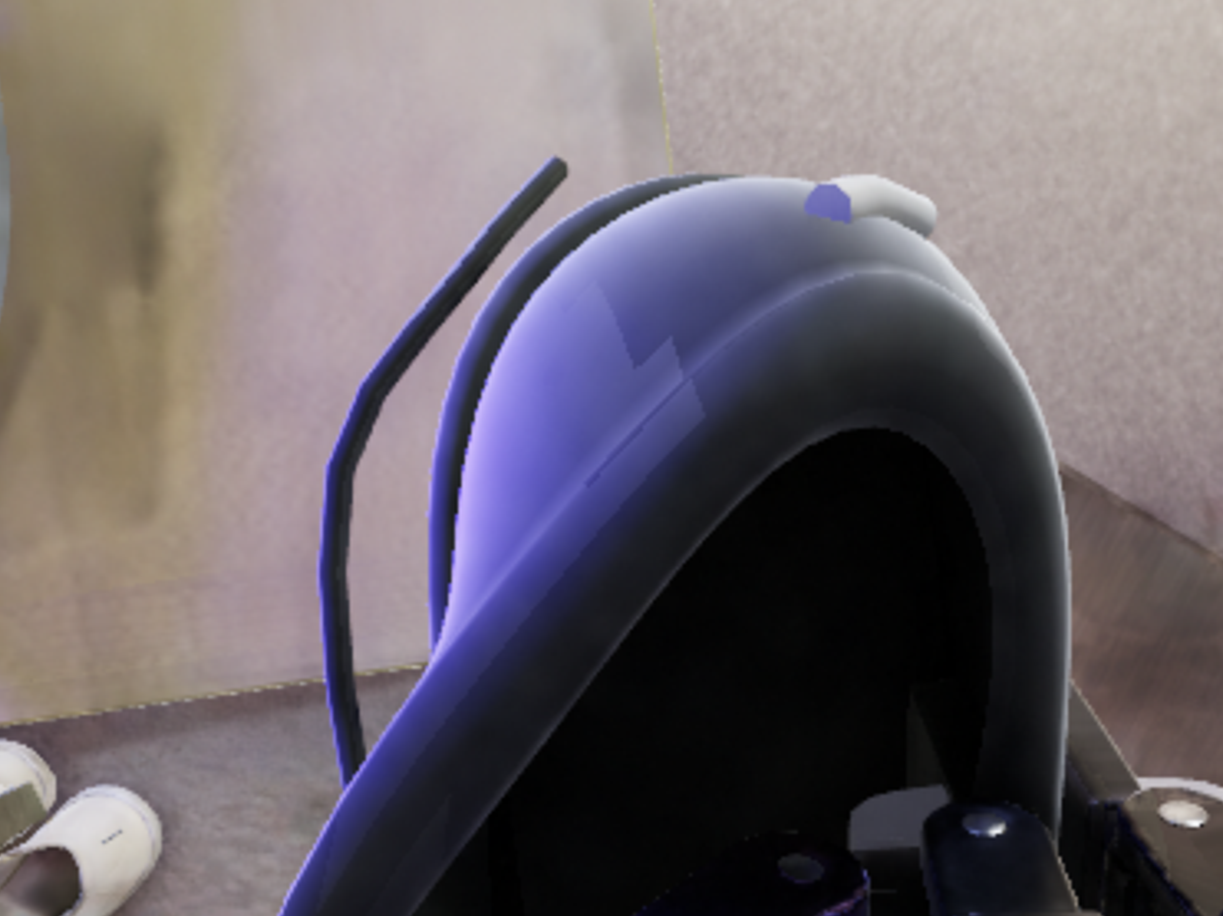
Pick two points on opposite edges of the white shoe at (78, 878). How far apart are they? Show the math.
Actual size ≈ 9.2 cm
Opposite edges: (36, 836), (112, 912)
Apparent size = √((112 − 36)² + (912 − 836)²) = 107 px
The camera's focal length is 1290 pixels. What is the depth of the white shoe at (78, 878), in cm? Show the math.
Depth = focal length × actual size ÷ apparent size = 1290 × 9.2 ÷ 107 = 110.9 cm
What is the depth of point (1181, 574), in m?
1.310
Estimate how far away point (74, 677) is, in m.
0.248
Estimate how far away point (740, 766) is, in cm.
16.6
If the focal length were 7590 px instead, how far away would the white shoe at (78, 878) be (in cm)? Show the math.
Depth = focal length × actual size ÷ apparent size = 7590 × 9.2 ÷ 107 = 652.6 cm
